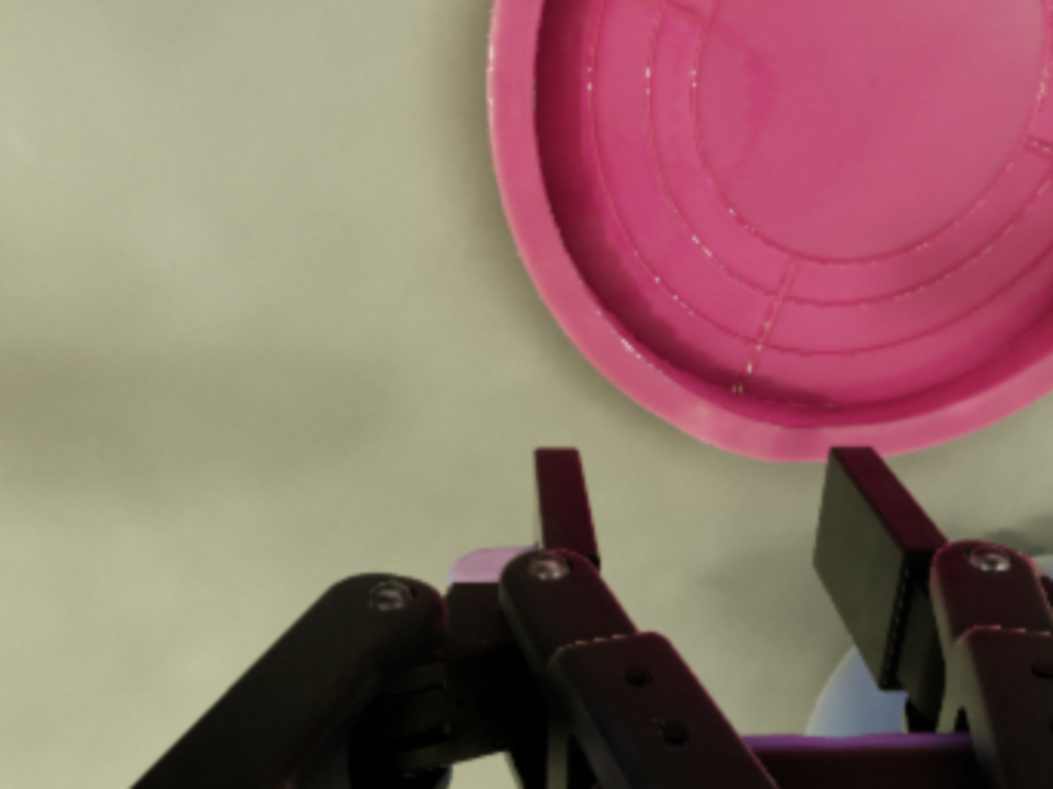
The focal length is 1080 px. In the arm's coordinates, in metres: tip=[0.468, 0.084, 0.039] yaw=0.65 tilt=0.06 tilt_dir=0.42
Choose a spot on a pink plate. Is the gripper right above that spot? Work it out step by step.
Pink plate: pixel (860, 106)
Going straight down, the gripper lands at: (608, 310)
Error right in the picture ≈ 0.056 m
Error up in the picture ≈ 0.047 m
Picture right, in the arm's axes = (cos(yaw), sin(yaw)) = (cos(0.65), sin(0.65)) = (0.796, 0.605)
Picture up, in the arm's axes = (-sin(yaw), cos(yaw)) = (-0.605, 0.796)
Move = error right · picture right + error up · picture up = 0.056 · (0.796, 0.605) + 0.047 · (-0.605, 0.796) = (0.016, 0.071) m
Target = tip + move = (0.468, 0.084) + (0.016, 0.071) = (0.484, 0.155) m
Length of the move = √(0.016² + 0.071²) = 0.073 m
Lined up (within 0.02 m)? 0.073 ≥ 0.02, so no
